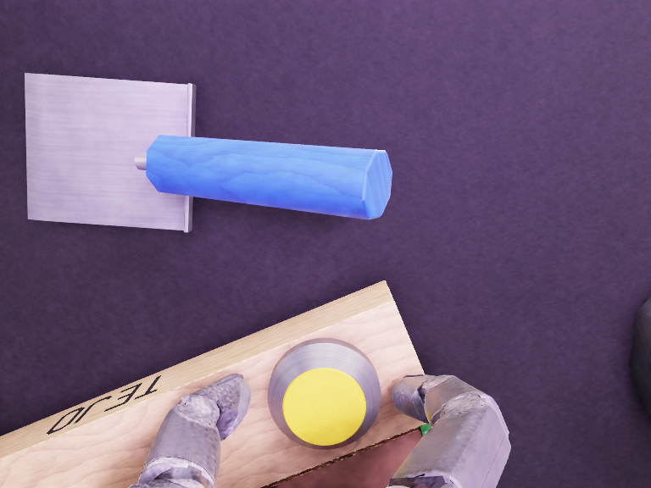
The yellow-topped disc width? Use mm. 43
Judging from the image, how far is the trowel at (108, 177) from the yellow-topped disc at (334, 413)? Use mm. 137
For the yellow-topped disc and the trowel, which is farther from the camera? trowel
